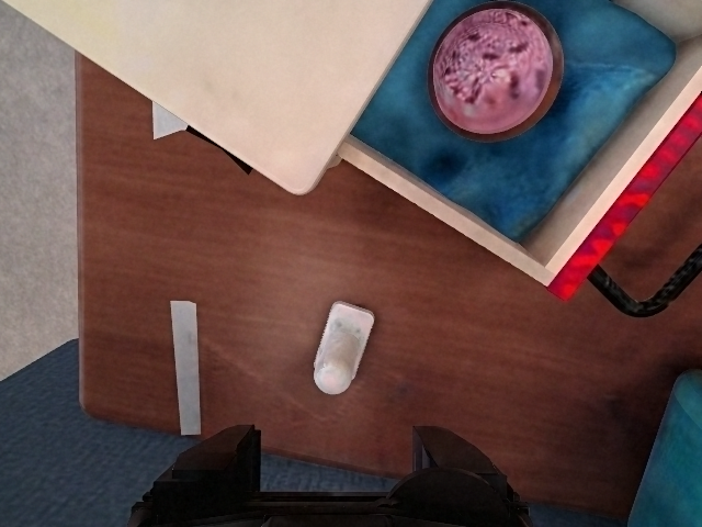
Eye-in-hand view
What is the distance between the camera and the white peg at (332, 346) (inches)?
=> approx. 10.3 inches
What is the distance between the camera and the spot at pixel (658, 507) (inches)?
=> approx. 9.8 inches
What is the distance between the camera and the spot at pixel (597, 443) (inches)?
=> approx. 11.6 inches
